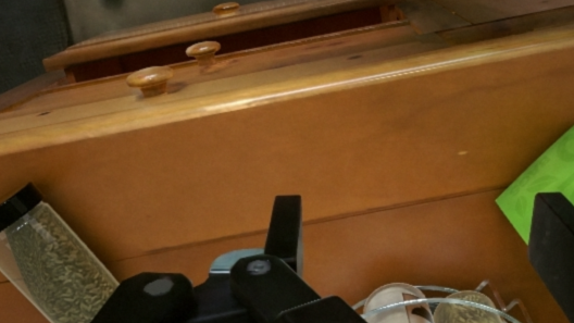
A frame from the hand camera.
Query: For the wire spice rack at (422,300), what's the left/right correction for the gripper? Use cm. Answer in a sentence.
Result: Relative to the jaws, the side-to-side position of the wire spice rack at (422,300) is 2.8 centimetres right.
Query: For the spice jar at (28,250), what's the left/right correction for the gripper? Use cm. Answer in a sentence.
Result: Relative to the jaws, the side-to-side position of the spice jar at (28,250) is 19.1 centimetres left.
Query: For the point at (245,170), what's the left/right correction for the gripper? Use cm. Answer in a sentence.
Result: Relative to the jaws, the side-to-side position of the point at (245,170) is 7.5 centimetres left.
Query: For the point at (353,117), what's the left/right correction for the gripper? Use cm. Answer in a sentence.
Result: Relative to the jaws, the side-to-side position of the point at (353,117) is 0.9 centimetres left.
Query: Up or down in the image to point at the wire spice rack at (422,300)? Answer in a sentence.
Result: In the wrist camera frame, the gripper points at the wire spice rack at (422,300) by going down.
Query: Which vertical adjustment, up or down in the camera picture, aims the jaws straight at the spice jar at (28,250)? Answer in a sentence.
Result: To point straight at the spice jar at (28,250), the robot's hand shifts in its camera picture down.
